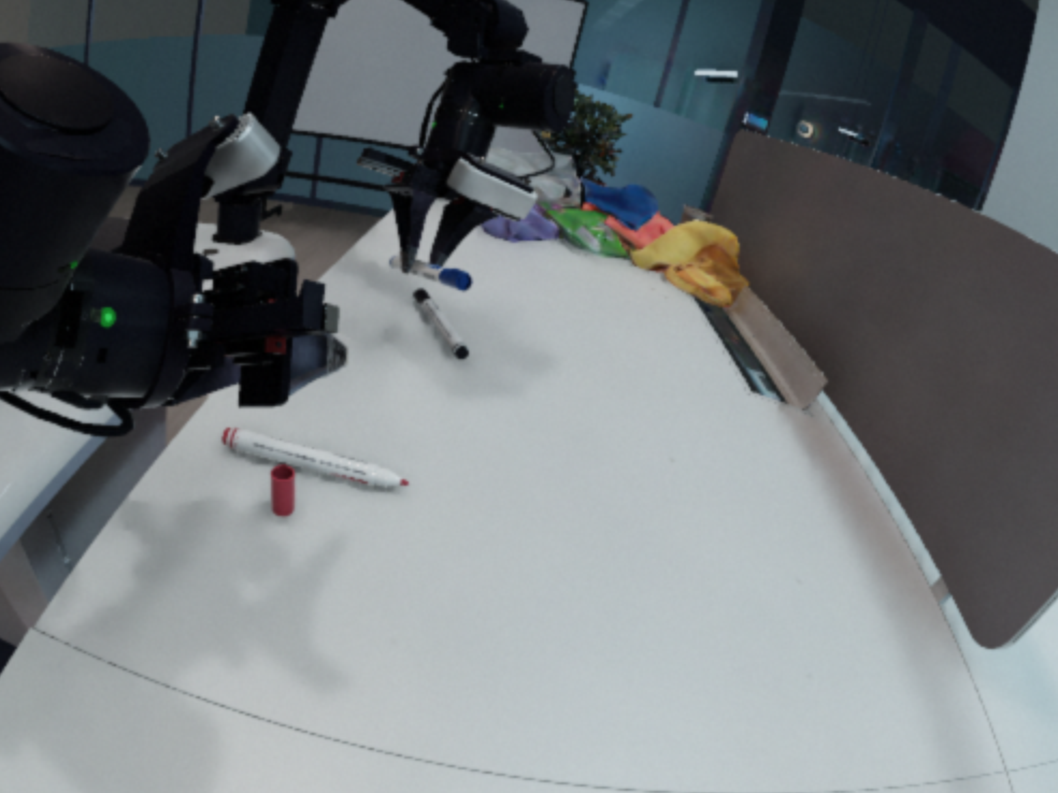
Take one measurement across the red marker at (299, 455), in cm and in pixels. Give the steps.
Actual size ≈ 13.3 cm
Edge pixels: (224, 435), (408, 484)
Size in pixels = √((408 - 224)² + (484 - 435)²) = 190 px
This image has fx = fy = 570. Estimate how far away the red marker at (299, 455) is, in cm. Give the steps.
Depth = focal length · actual size / size in pixels = 570 · 13.3 / 190 = 39.9 cm
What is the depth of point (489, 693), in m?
0.276
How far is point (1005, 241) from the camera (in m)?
0.336
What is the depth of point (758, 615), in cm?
34.9
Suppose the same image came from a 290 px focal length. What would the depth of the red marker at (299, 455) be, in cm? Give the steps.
Depth = focal length · actual size / size in pixels = 290 · 13.3 / 190 = 20.3 cm
